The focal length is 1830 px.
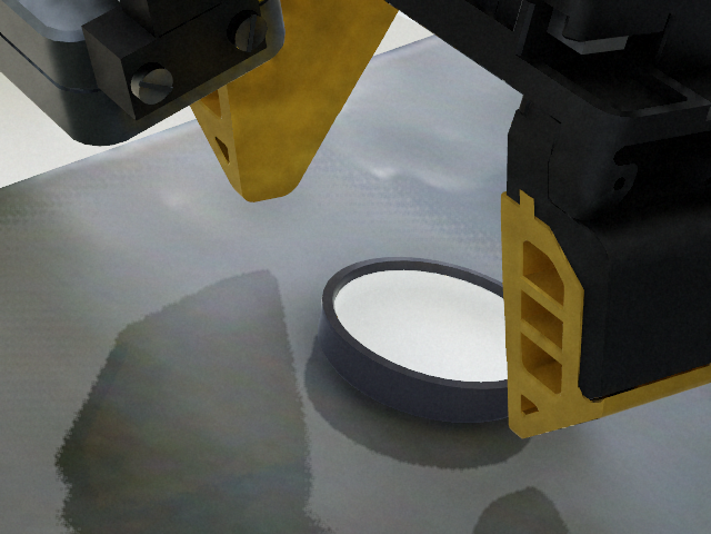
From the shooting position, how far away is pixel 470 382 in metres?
0.360

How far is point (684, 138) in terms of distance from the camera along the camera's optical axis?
0.309 m

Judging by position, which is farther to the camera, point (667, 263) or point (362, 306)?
point (362, 306)

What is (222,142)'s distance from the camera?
401mm

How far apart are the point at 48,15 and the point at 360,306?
0.128 m

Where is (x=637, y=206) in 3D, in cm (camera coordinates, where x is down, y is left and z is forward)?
(-1.0, -4.6, 30.0)

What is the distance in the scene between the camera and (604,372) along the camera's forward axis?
12.20 inches

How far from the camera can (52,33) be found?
27.9 cm

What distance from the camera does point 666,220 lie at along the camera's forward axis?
0.301 metres

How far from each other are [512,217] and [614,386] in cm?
3.4

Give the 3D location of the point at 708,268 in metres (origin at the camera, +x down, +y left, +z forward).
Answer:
(0.000, -0.060, 0.312)

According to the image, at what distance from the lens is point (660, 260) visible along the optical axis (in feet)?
0.984

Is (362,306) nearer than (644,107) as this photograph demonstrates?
No

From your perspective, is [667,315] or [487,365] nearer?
[667,315]

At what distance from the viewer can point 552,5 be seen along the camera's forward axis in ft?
0.946

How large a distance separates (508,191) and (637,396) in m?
0.045

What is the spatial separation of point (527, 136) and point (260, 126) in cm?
11.0
